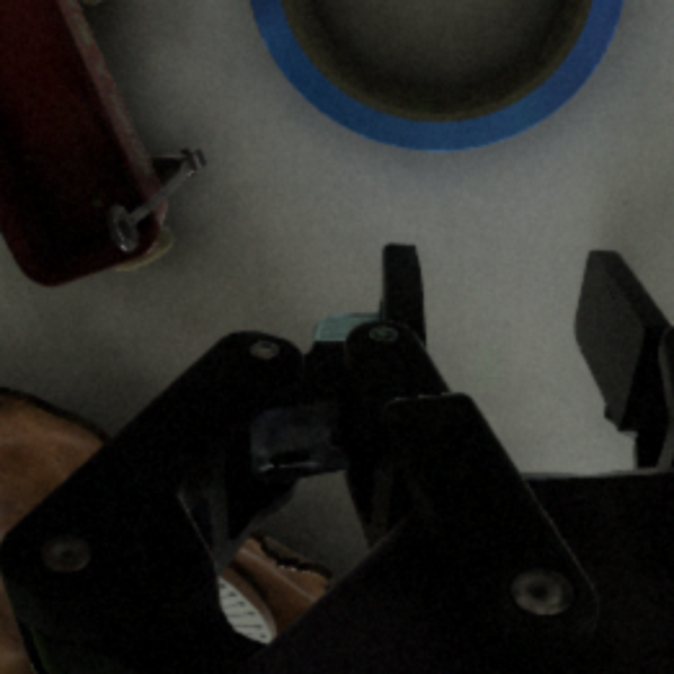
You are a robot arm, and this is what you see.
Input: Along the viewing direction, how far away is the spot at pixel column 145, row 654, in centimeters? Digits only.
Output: 7.8
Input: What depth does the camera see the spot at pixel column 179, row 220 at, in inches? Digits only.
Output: 9.7
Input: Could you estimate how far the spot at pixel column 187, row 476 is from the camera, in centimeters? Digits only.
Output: 9.5
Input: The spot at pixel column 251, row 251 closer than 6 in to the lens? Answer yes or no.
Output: no
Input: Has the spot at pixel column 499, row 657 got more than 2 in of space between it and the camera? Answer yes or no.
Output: yes
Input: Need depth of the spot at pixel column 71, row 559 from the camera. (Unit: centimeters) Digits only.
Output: 7.9
